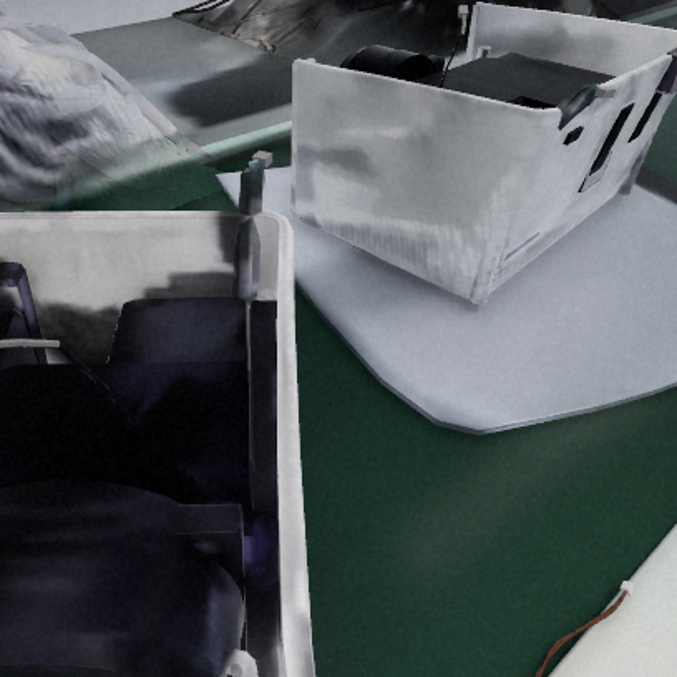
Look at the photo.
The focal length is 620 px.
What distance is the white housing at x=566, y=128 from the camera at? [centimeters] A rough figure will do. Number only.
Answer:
34
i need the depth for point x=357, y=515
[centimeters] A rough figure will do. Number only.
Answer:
28
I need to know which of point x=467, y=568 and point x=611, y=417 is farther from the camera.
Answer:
point x=611, y=417
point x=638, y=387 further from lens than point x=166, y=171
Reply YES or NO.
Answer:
NO
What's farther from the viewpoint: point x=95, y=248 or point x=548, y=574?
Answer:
point x=548, y=574
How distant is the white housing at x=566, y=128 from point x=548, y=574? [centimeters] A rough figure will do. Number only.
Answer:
22
